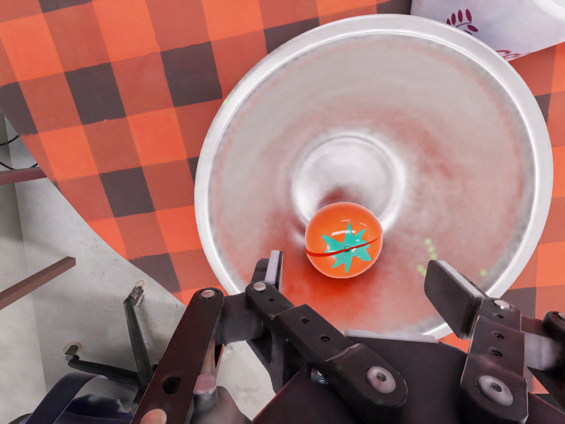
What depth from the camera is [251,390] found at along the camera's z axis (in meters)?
1.259

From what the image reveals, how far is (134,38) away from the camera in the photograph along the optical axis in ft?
0.679

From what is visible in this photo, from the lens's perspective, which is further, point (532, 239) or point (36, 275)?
point (36, 275)

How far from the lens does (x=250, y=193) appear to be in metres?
0.204

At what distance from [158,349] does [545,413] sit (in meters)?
1.432

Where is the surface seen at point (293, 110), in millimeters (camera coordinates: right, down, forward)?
(8, -70, 188)

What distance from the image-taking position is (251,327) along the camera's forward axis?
0.353 ft

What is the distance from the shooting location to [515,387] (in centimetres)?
6.3

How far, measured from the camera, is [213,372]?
3.69 inches

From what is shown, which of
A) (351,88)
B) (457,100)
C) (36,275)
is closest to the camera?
(457,100)

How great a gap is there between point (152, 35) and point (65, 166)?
135 mm

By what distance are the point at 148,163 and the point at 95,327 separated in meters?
1.331

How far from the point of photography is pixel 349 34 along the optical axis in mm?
132

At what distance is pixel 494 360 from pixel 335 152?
17.1cm

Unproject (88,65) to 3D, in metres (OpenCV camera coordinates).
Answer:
(-0.153, -0.115, 0.214)

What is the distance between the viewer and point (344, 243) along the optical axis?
0.631ft

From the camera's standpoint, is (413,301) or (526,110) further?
(413,301)
